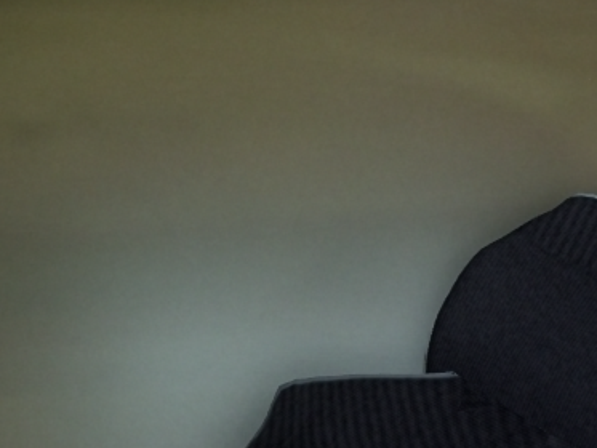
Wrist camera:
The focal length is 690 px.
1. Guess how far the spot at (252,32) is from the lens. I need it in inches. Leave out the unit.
6.9
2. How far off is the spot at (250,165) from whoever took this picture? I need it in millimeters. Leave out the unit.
161
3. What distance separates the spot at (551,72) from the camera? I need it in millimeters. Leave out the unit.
173
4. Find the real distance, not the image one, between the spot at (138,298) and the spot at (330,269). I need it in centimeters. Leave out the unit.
4.2
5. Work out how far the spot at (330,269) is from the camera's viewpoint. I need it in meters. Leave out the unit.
0.152
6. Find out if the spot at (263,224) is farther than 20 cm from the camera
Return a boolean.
False
